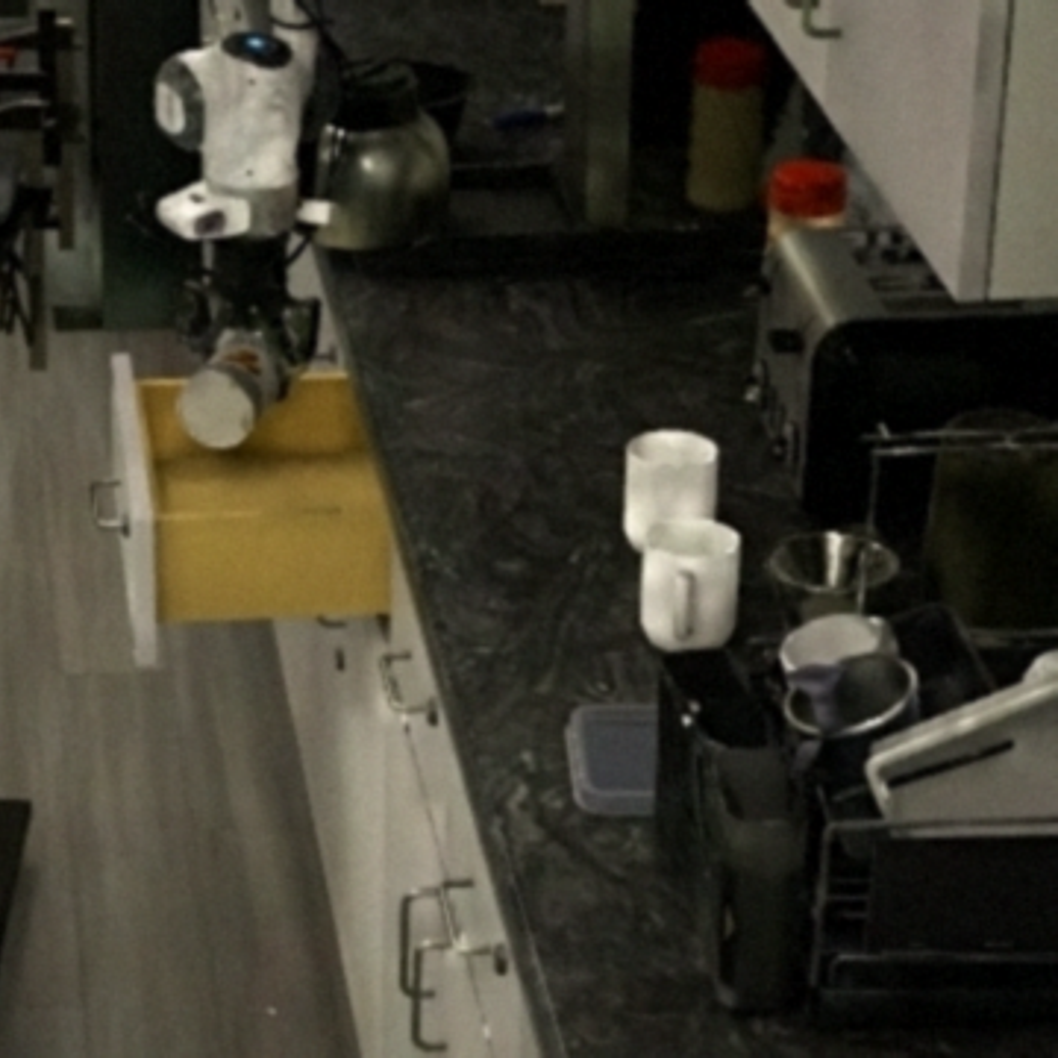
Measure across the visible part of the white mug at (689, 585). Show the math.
Physical size ≈ 7.7 cm
Opposite edges: (641, 582), (737, 588)
Size in the image = √((737 - 641)² + (588 - 582)²) = 96 px
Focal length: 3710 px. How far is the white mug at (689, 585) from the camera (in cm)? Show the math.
Depth = focal length · physical size / size in the image = 3710 · 7.7 / 96 = 297.6 cm
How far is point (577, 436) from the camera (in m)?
3.439
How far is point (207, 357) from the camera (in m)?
3.610
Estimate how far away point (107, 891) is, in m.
4.413
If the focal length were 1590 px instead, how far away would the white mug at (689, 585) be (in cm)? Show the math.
Depth = focal length · physical size / size in the image = 1590 · 7.7 / 96 = 127.5 cm
